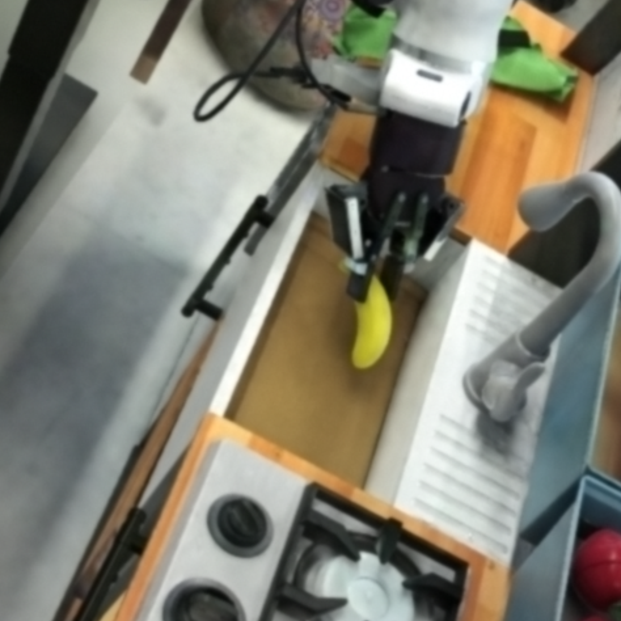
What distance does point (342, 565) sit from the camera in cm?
102.1

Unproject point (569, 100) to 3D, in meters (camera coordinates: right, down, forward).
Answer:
(0.275, -0.224, 1.520)

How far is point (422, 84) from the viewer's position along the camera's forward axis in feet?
3.634

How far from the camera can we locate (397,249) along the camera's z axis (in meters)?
1.243

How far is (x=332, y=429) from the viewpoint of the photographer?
4.073ft

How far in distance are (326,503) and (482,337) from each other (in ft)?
0.888

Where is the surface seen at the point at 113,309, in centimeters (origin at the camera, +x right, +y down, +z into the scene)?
(-25.0, -0.1, 183.5)

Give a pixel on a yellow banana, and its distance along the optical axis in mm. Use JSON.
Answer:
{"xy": [366, 353], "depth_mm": 1235}

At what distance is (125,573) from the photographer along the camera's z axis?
1208 mm

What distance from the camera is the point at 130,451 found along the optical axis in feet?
5.654

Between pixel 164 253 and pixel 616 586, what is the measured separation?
43.19 inches

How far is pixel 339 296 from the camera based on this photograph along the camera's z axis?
1335mm

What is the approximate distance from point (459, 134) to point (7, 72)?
1.965ft

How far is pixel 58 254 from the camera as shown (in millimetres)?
1848

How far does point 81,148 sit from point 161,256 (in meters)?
0.193
